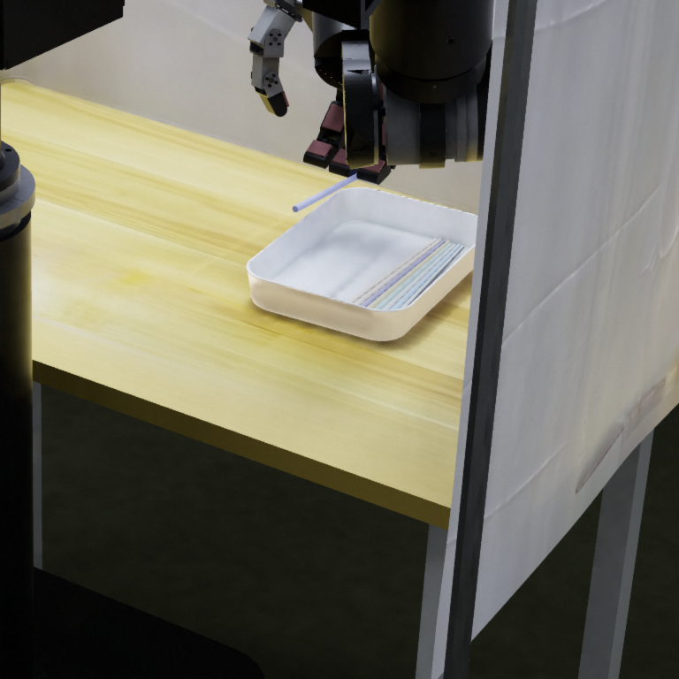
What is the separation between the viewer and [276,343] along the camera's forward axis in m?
2.36

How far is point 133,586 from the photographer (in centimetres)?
326.3

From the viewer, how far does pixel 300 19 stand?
2.43 metres

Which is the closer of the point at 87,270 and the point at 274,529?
the point at 87,270

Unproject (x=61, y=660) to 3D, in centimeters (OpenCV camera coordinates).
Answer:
(-30.2, 34.9, 243.0)

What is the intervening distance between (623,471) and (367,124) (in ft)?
2.53

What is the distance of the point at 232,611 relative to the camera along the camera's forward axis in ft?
10.57

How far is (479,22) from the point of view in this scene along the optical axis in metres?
1.89

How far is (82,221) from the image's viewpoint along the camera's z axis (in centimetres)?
259.9

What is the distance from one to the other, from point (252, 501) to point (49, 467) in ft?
1.09

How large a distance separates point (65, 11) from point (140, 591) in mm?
1485

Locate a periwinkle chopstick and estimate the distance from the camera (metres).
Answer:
(306,203), 2.389 metres

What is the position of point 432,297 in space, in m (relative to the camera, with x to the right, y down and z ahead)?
(0.101, -0.046, 2.431)

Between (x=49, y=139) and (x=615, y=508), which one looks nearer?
(x=615, y=508)

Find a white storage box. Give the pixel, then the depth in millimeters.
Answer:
(319,294), 2373 millimeters

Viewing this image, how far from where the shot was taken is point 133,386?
226.2 centimetres

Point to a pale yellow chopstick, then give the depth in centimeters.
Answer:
(397, 284), 248.1 centimeters

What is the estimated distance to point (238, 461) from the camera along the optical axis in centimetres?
359.1

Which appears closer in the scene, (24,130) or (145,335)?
(145,335)

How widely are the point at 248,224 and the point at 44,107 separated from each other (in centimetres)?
42.5
